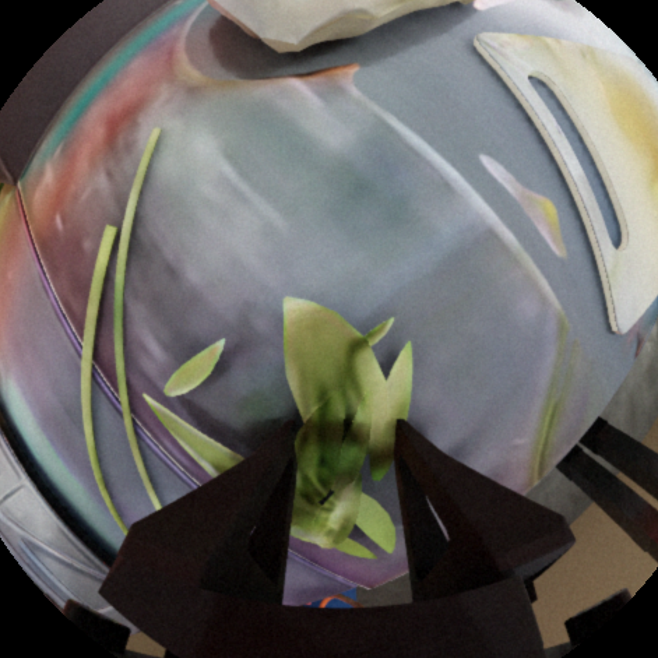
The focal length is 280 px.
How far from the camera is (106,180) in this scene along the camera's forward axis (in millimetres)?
110

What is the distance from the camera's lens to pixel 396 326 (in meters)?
0.116

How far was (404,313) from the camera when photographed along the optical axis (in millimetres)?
115

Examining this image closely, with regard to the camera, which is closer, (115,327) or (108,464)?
(115,327)

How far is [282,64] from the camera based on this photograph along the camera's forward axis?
9.7cm

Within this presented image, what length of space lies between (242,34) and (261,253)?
0.150 metres

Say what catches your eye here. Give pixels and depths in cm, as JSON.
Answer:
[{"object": "cutting board", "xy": [625, 274], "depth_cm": 9.6}, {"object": "long green vegetable stalk", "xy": [85, 362], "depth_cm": 12.1}]

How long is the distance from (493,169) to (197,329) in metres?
0.163

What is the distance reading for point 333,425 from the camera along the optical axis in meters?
0.097

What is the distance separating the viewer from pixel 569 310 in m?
0.110

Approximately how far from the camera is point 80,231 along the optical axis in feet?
0.379

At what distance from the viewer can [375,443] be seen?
0.102m

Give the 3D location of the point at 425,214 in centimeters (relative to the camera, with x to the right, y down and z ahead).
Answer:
(4.2, -5.0, 10.8)

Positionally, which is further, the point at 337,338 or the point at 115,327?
the point at 115,327

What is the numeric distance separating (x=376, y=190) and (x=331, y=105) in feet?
0.167

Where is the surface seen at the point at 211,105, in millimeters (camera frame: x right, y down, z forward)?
(-63, -117, 102)

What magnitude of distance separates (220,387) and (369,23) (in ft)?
0.623

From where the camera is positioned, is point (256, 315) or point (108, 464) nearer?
point (256, 315)
